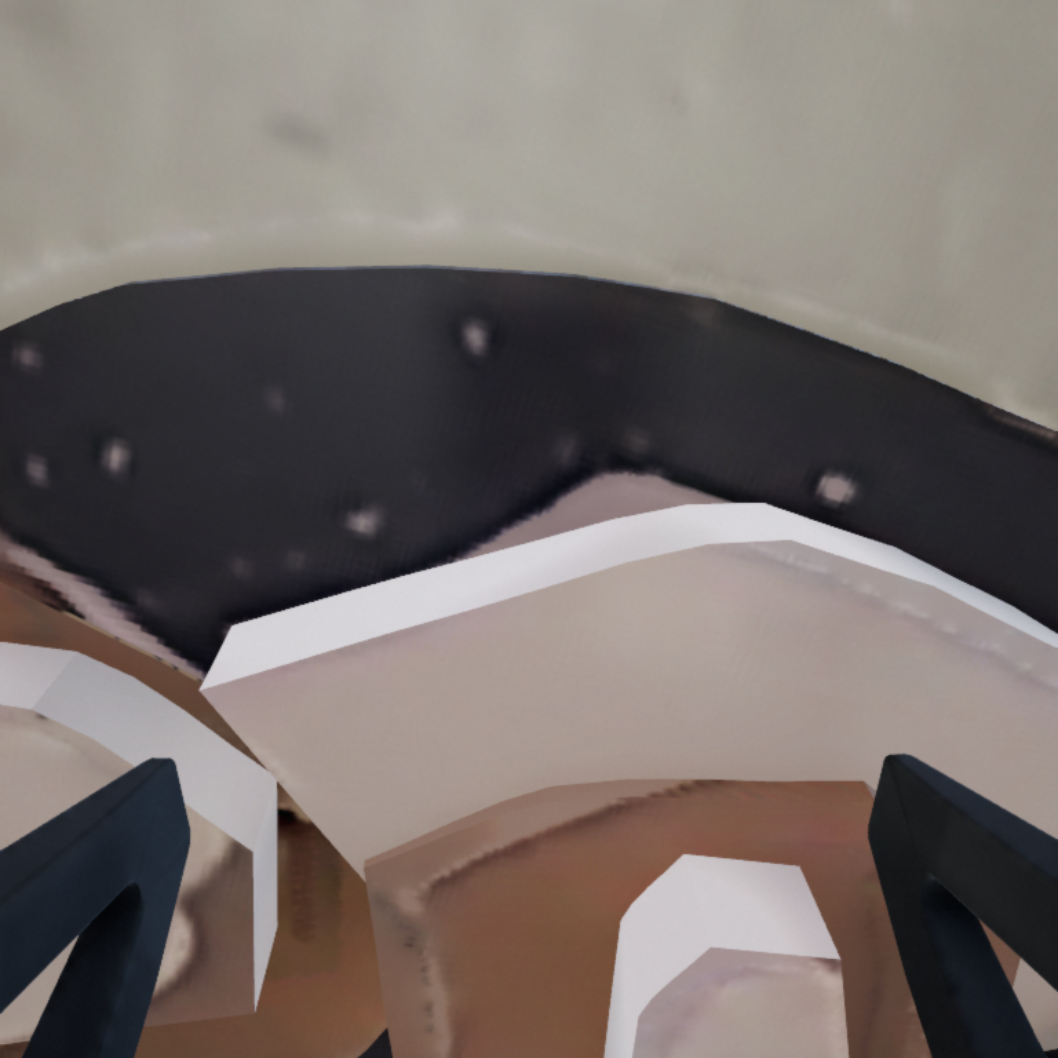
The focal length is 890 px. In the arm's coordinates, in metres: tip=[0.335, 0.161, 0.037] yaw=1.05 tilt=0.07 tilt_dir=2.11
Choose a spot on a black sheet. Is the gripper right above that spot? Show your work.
Black sheet: at (171, 426)
Where the gripper would land: (508, 493)
Error right in the image: about -0.076 m
Error up in the image: about 0.016 m
Image right, in the arm's axes = (cos(yaw), sin(yaw)) = (cos(1.05), sin(1.05)) = (0.498, 0.867)
Image up, in the arm's axes = (-sin(yaw), cos(yaw)) = (-0.867, 0.498)
Move = error right * image right + error up * image up = -0.076 * (0.498, 0.867) + 0.016 * (-0.867, 0.498) = (-0.052, -0.058) m
Goal = tip + move = (0.335, 0.161) + (-0.052, -0.058) = (0.283, 0.103) m
Distance to move = sqrt((-0.052)^2 + (-0.058)^2) = 0.078 m
Lined up (within 0.02 m)? 0.078 >= 0.02, so no
